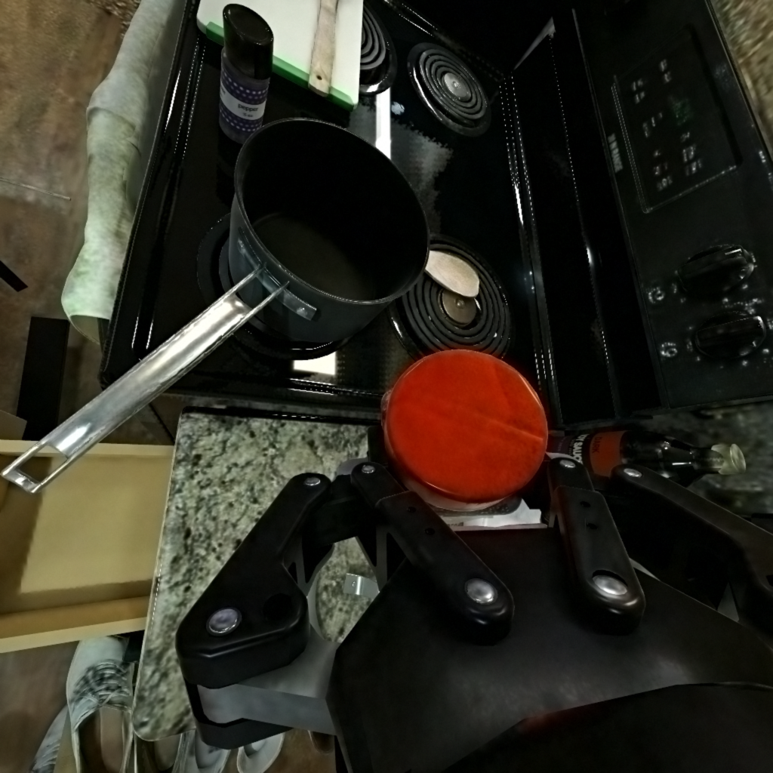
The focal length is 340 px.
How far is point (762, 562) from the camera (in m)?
0.076
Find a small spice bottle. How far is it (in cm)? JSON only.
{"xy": [242, 109], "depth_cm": 36.2}
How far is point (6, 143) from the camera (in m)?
1.057
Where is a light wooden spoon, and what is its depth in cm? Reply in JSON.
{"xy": [450, 265], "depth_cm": 49.0}
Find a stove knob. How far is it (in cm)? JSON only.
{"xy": [740, 332], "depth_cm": 33.8}
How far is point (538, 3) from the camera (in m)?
0.660
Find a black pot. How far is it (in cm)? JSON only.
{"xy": [328, 269], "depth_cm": 39.8}
